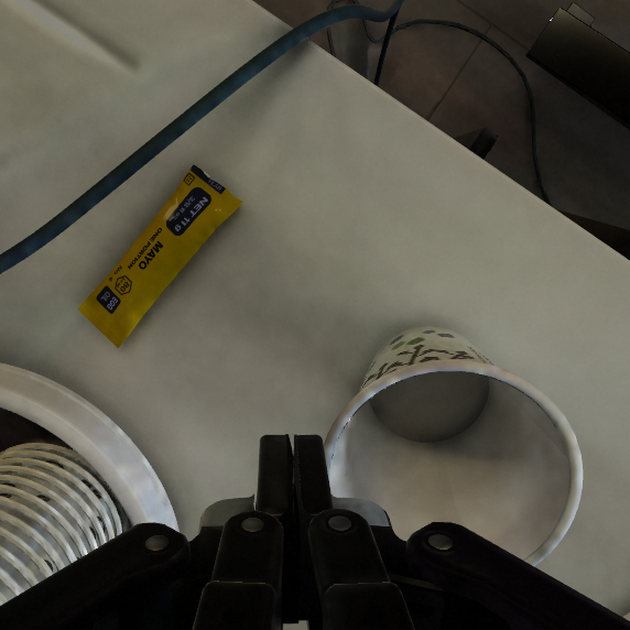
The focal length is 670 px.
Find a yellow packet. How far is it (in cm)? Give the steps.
Position in the image: (187, 231)
Opposite edges: (95, 326), (217, 183)
Apparent size = √((217 - 95)² + (326 - 183)²) = 188 px
True size ≈ 9.8 cm
Distance from the camera = focal length · true size / apparent size = 670 · 9.8 / 188 = 34.9 cm
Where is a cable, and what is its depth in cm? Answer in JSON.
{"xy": [173, 133], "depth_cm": 26.4}
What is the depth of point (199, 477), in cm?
37.6
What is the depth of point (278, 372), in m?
0.349
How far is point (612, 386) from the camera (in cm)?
32.4
